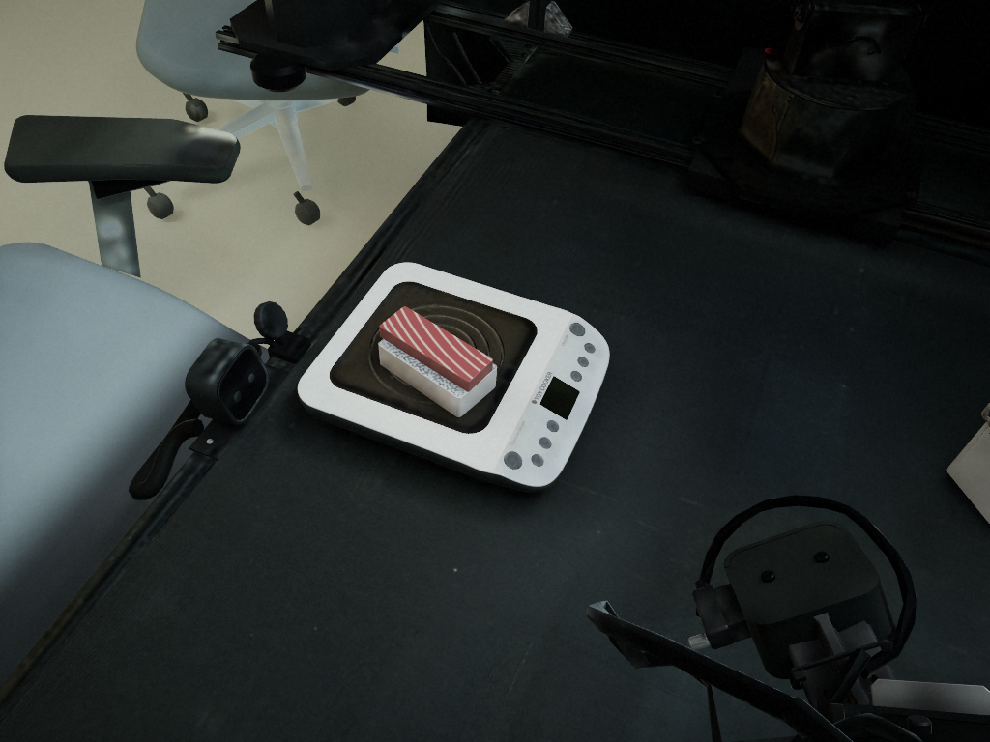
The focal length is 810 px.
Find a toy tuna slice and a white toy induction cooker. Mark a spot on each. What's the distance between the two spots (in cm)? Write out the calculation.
Toy tuna slice: pixel (412, 333), depth: about 51.9 cm
White toy induction cooker: pixel (564, 390), depth: about 54.1 cm
Offset in the image plane: about 10.6 cm
Depth offset = 54.1 - 51.9 = 2.2 cm
Distance = sqrt(offset in the image plane^2 + depth offset^2) = sqrt(10.6^2 + 2.2^2) = 10.8 cm
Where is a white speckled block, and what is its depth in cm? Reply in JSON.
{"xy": [432, 386], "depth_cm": 51.2}
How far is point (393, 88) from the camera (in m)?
0.84
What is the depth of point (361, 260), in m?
0.67
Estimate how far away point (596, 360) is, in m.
0.57
